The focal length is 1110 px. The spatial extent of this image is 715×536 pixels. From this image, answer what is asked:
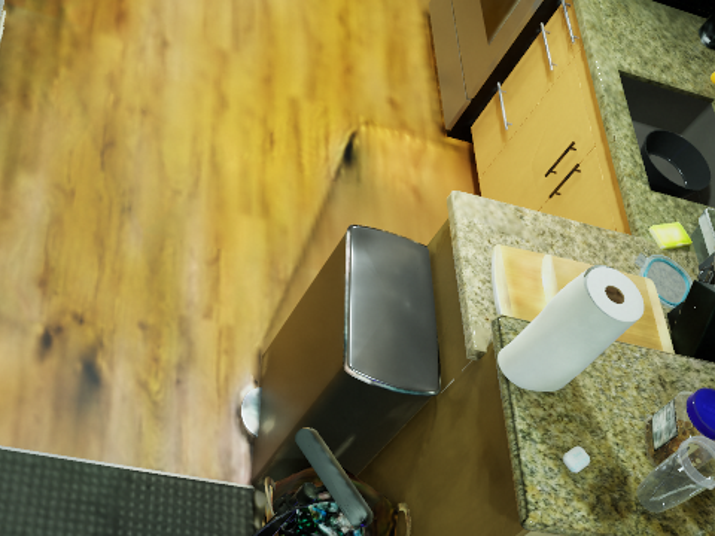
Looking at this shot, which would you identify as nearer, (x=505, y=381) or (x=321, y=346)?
(x=505, y=381)

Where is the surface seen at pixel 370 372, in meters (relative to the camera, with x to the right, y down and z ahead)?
(0.030, 0.249, 2.633)

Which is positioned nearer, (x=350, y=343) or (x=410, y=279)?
(x=350, y=343)

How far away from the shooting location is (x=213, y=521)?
9.766 feet

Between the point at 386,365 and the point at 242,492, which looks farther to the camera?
the point at 242,492

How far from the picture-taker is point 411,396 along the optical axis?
267.8 centimetres

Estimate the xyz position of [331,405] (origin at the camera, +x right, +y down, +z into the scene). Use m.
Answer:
(-0.064, 0.339, 2.727)

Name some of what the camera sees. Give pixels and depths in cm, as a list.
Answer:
- knife block (699, 332): 271.1 cm
- colourless cup (672, 478): 223.7 cm

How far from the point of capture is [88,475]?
2902 millimetres

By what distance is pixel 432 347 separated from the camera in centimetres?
276.1

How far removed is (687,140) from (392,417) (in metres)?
1.494

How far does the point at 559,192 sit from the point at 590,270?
4.186ft

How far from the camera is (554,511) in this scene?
222.7cm

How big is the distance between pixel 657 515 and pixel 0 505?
158.1cm

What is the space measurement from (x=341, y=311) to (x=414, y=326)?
0.188 meters

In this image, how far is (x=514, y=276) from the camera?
2703 mm

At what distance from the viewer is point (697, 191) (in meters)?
3.483

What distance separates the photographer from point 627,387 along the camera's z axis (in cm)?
251.7
